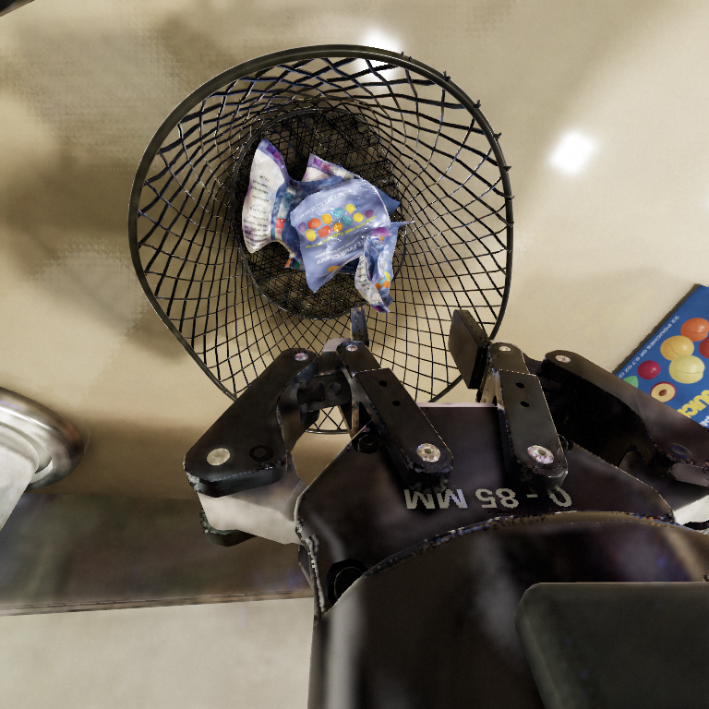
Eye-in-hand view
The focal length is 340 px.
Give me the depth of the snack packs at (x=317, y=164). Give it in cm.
The snack packs at (x=317, y=164) sits about 21.5cm away.
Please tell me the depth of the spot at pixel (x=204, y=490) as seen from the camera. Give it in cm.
Roughly 7.7cm.
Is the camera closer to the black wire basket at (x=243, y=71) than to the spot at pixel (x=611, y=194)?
Yep
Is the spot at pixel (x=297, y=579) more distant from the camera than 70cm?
Nope
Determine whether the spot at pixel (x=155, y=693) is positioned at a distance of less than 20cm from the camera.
Nope
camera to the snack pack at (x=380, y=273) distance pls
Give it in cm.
Somewhere near 21.1cm.
